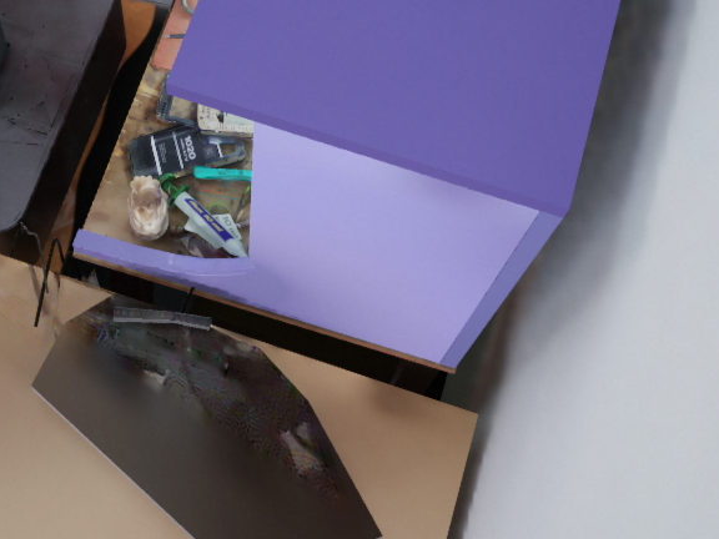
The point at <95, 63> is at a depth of 2.03 m.
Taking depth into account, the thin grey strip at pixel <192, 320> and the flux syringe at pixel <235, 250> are 0.10 m apart.
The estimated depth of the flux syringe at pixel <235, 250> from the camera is 1.41 m.
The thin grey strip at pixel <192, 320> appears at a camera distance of 1.35 m.
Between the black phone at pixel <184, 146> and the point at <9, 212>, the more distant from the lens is the point at <9, 212>.
